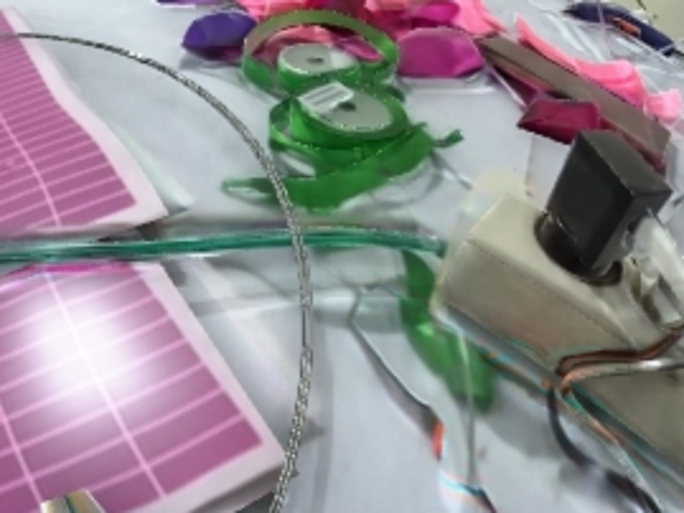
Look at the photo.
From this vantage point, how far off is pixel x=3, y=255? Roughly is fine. 17 cm
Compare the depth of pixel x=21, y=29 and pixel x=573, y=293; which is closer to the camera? pixel x=573, y=293
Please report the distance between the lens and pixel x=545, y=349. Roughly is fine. 20 cm
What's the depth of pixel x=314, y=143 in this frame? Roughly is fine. 27 cm
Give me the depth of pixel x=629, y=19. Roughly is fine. 59 cm
